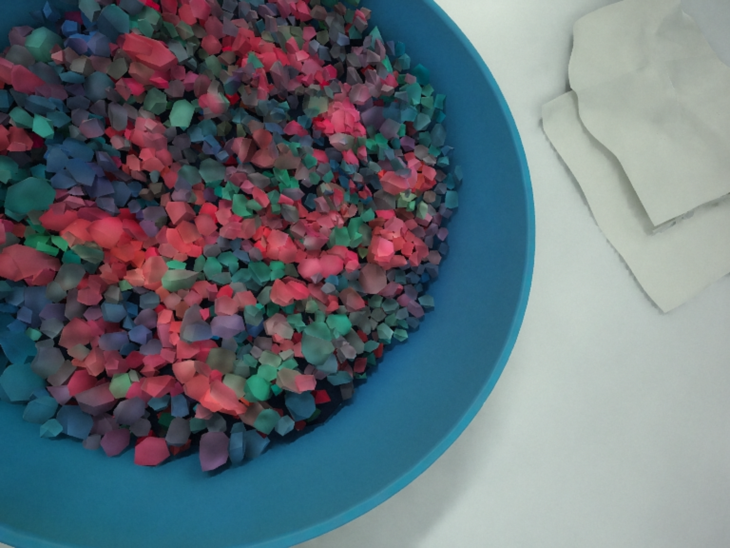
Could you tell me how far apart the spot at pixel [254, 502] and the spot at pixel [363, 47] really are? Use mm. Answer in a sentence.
The spot at pixel [363, 47] lies at a distance from the spot at pixel [254, 502] of about 137 millimeters.
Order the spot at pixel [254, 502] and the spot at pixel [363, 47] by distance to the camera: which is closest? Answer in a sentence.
In the comparison between the spot at pixel [254, 502] and the spot at pixel [363, 47], the closer to the camera is the spot at pixel [254, 502].
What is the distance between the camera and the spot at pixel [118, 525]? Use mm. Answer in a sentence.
Looking through the camera, the spot at pixel [118, 525] is about 91 millimeters away.
